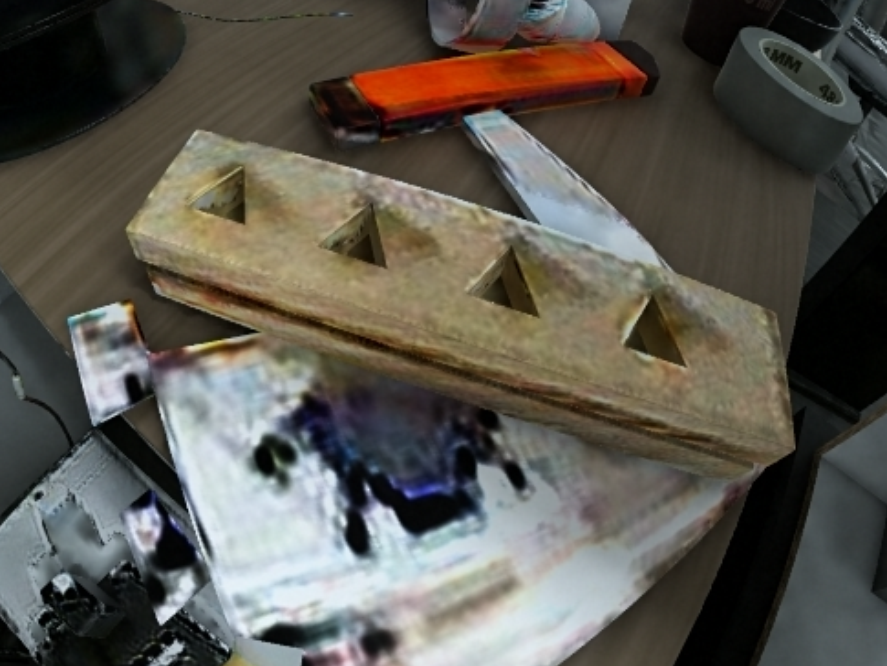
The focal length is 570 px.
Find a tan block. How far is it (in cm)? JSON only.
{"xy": [293, 240], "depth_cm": 17.2}
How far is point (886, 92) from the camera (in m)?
1.019
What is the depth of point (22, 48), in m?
0.246
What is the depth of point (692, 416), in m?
0.145
